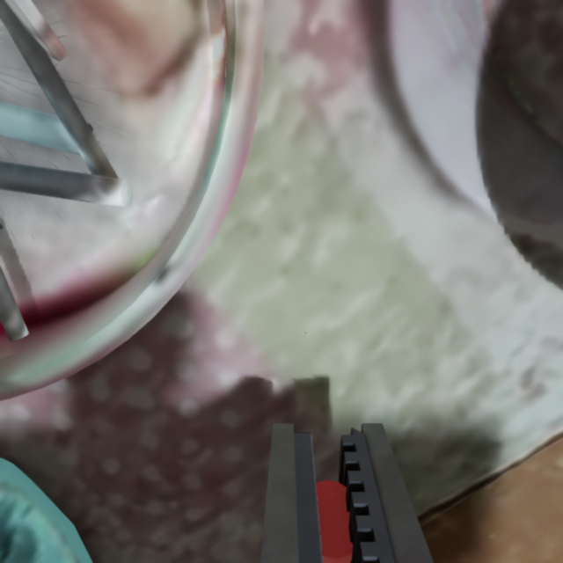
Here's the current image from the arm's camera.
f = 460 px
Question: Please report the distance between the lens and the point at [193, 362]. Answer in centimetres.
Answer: Approx. 10.2 cm

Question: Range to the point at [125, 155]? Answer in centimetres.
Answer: Approx. 5.9 cm

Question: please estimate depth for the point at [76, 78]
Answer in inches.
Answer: Approx. 2.2 in

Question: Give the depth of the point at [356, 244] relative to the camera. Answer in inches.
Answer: Approx. 3.7 in

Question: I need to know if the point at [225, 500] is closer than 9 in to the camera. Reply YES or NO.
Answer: YES

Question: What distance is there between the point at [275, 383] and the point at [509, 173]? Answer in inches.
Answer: Approx. 2.5 in

